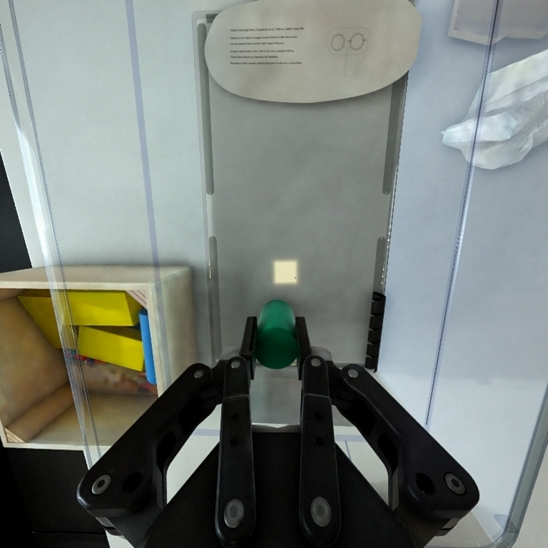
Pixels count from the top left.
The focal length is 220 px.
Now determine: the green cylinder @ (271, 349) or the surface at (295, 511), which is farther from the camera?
The green cylinder @ (271, 349).
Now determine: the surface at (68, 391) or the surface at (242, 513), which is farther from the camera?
The surface at (68, 391).
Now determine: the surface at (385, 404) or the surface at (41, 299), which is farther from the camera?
The surface at (41, 299).
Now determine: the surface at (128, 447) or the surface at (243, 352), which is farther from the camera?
The surface at (243, 352).
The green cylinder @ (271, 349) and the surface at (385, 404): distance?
Around 70 mm.
